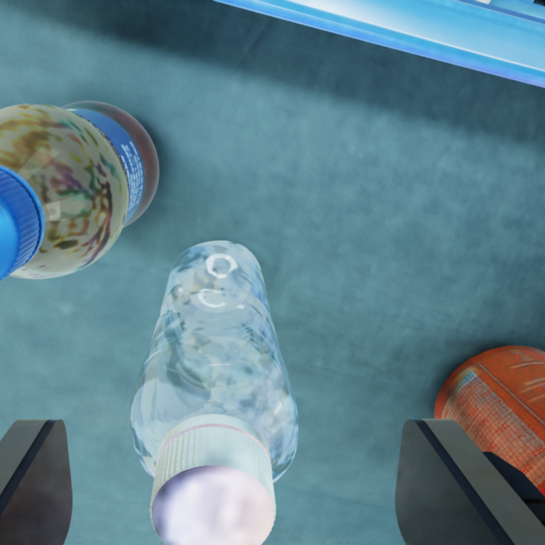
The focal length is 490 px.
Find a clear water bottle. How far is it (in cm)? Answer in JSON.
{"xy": [202, 357], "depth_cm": 14.6}
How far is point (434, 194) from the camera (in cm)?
27.3
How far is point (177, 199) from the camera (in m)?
0.27
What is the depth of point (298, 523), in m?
0.35
